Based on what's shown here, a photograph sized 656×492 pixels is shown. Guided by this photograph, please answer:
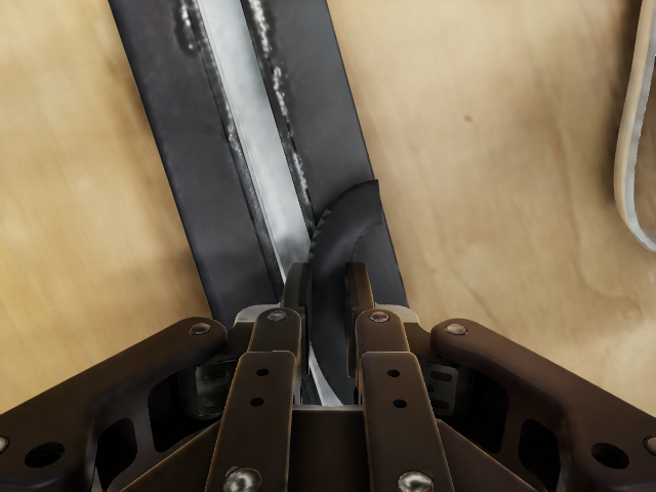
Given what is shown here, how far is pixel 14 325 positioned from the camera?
19.7 centimetres

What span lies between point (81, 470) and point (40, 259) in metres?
0.128

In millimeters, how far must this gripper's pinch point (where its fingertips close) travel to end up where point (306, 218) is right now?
25

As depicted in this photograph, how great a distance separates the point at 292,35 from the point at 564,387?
12.9 cm

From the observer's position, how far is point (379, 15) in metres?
0.183

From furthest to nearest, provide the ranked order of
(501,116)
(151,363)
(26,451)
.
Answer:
(501,116)
(151,363)
(26,451)

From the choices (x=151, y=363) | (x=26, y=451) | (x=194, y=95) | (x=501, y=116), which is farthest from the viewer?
(x=501, y=116)

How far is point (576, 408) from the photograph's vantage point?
0.323 feet

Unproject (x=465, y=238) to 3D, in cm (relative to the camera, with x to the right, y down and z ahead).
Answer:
(5.2, -0.3, 19.7)

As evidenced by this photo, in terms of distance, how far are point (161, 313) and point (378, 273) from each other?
84mm

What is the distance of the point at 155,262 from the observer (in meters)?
0.195

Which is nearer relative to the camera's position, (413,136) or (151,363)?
(151,363)

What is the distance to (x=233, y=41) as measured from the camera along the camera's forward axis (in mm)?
179

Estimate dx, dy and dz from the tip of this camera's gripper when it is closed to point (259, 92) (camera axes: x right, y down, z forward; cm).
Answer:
(-2.4, -6.8, 0.6)

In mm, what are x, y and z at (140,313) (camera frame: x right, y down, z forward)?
(-71, 25, 198)

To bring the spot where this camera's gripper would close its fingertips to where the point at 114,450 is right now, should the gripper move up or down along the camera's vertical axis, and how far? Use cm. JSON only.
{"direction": "down", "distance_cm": 3.1}

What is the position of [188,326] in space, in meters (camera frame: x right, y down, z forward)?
(-0.034, 0.020, 0.126)

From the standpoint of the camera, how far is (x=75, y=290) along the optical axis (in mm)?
195

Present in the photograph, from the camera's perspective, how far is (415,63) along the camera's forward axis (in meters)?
0.186

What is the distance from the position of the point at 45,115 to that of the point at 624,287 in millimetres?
225

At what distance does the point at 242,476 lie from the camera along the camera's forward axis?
0.077 metres

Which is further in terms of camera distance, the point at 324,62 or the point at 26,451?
the point at 324,62

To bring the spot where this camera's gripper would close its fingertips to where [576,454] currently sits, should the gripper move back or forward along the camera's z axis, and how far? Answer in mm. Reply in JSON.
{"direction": "back", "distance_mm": 87}

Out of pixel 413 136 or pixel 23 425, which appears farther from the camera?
pixel 413 136

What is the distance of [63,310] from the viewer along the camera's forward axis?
0.196 metres

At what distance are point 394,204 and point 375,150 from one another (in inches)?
0.84

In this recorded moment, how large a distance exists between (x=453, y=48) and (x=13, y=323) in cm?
19.2
